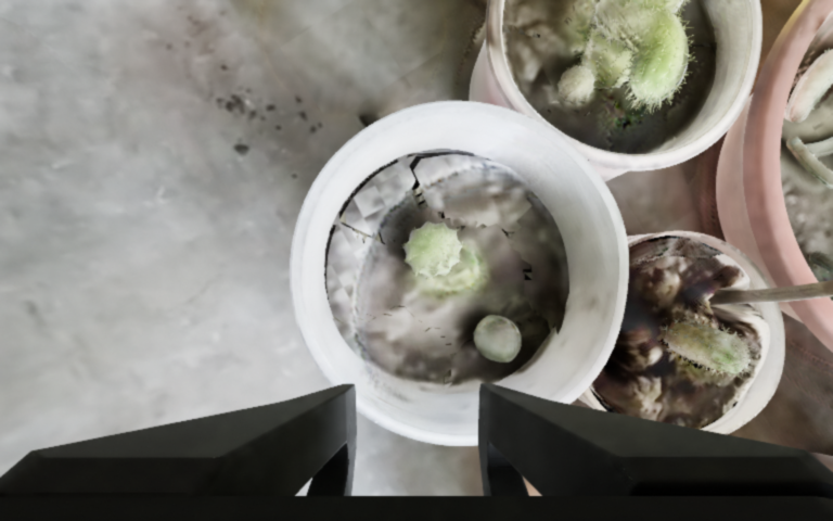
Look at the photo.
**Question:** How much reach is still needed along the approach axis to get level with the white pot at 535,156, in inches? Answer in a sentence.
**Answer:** The axial distance from the jaws to the white pot at 535,156 is 3.6 inches.

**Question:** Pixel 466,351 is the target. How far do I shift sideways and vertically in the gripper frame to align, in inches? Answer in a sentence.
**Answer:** The alignment correction needed for pixel 466,351 in the gripper's frame is 0.7 inches to the right and 0.9 inches down.

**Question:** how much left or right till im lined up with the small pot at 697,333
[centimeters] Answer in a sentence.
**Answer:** With respect to the gripper tips, the lateral displacement of the small pot at 697,333 is 10.7 centimeters to the right.

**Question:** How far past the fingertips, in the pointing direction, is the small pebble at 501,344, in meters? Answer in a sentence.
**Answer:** Measured along the approach axis, the fingertips are short of the small pebble at 501,344 by 0.077 meters.

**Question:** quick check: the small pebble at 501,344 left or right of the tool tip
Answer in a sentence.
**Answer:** In this image, the small pebble at 501,344 sits on the gripper's right.

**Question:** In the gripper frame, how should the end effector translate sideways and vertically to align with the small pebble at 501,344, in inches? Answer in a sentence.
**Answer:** The alignment correction needed for the small pebble at 501,344 in the gripper frame is 1.2 inches to the right and 0.6 inches down.

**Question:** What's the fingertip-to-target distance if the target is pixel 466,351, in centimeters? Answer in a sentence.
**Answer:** The distance separating pixel 466,351 from the fingertips is 9.4 centimeters.

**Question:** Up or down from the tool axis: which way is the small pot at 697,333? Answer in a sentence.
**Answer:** For pointing at the small pot at 697,333, the required vertical shift in the end effector's frame is down.

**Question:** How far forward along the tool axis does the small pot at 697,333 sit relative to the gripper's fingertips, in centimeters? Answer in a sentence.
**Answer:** To be level with the small pot at 697,333, the gripper must still advance 9.3 centimeters.

